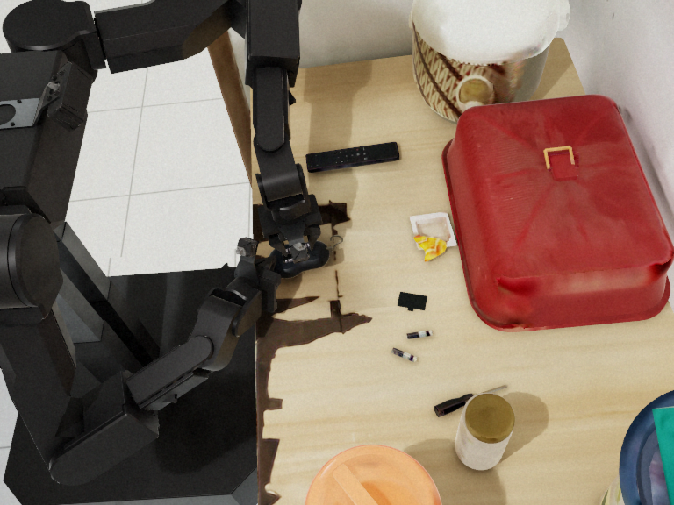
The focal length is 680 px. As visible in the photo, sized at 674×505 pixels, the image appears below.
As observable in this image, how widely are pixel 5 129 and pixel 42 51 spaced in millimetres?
155

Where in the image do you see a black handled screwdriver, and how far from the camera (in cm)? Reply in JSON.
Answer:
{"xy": [441, 408], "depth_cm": 106.8}

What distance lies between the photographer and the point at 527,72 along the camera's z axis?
126.5 centimetres

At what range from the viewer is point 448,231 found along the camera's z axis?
1.26 metres

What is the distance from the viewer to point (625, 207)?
3.594 feet

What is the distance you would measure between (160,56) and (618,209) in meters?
0.79

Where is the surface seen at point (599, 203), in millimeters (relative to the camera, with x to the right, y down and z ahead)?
(426, -79, 1100)

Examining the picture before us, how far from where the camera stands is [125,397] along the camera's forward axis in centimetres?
103.9

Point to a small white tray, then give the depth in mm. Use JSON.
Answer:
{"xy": [430, 237], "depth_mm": 1242}

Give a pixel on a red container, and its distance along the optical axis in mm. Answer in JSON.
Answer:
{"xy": [533, 206], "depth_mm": 1107}

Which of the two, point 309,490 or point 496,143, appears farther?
point 496,143

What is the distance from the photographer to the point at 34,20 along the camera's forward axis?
40.96 inches

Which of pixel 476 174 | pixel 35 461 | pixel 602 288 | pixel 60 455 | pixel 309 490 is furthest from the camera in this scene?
pixel 35 461

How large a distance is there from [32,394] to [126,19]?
59.5cm

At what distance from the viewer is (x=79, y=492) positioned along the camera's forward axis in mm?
1564

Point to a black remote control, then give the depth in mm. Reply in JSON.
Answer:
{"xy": [317, 165], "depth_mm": 1359}

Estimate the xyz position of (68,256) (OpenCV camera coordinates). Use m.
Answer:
(-0.505, 0.007, 1.278)

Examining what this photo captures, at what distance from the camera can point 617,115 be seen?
1210mm

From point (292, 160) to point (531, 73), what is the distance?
0.52 metres

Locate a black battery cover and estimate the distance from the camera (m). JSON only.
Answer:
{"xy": [409, 303], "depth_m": 1.192}

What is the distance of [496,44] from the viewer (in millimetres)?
1196

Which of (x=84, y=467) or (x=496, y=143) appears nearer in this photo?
(x=84, y=467)
